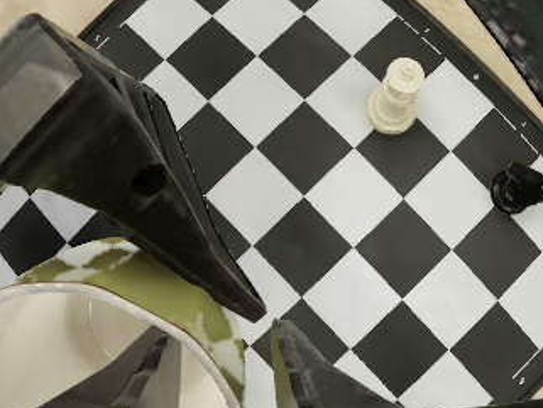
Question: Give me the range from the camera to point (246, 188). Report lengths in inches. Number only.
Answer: 11.1

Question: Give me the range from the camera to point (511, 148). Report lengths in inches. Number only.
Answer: 10.9

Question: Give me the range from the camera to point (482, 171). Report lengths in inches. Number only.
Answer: 10.8

